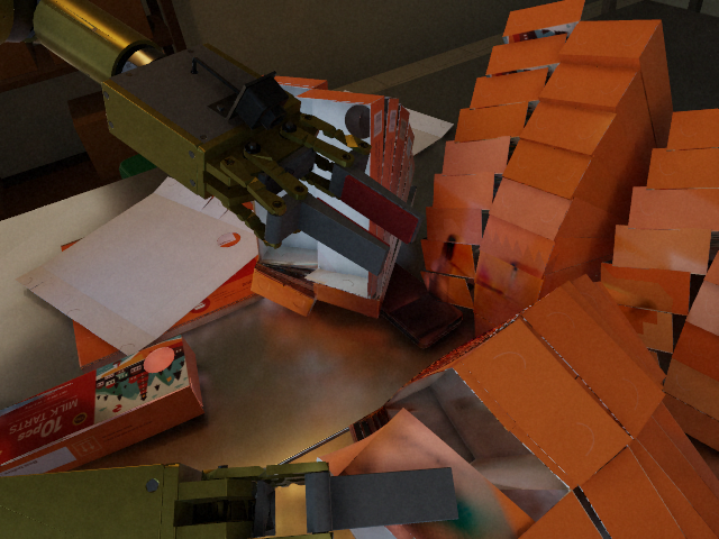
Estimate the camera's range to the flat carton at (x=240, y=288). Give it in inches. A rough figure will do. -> 33
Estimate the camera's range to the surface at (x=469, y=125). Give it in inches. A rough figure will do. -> 27
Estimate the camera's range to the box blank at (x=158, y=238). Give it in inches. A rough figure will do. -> 38
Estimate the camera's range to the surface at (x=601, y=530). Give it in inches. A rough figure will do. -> 14
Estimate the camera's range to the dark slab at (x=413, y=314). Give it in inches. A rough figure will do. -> 30
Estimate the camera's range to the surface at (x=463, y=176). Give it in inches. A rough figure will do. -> 27
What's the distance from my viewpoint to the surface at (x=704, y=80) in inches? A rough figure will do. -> 47
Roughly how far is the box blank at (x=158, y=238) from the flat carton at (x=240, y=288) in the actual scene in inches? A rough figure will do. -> 9
